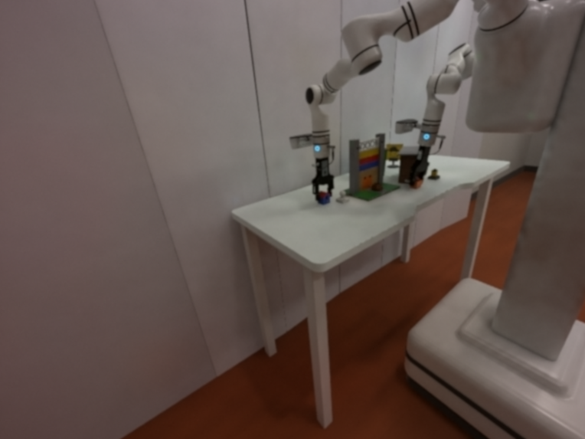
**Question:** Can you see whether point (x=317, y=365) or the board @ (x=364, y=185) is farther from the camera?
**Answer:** the board @ (x=364, y=185)

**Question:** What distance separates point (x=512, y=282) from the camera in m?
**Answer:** 0.749 m

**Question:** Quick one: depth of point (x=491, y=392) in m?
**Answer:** 0.739 m

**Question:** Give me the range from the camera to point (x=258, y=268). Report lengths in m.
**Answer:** 1.028 m

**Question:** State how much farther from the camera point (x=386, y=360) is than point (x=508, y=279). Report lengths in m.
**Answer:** 0.386 m

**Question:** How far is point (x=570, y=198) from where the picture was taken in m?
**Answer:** 0.598 m

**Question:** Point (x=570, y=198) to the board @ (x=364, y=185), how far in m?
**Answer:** 0.548 m

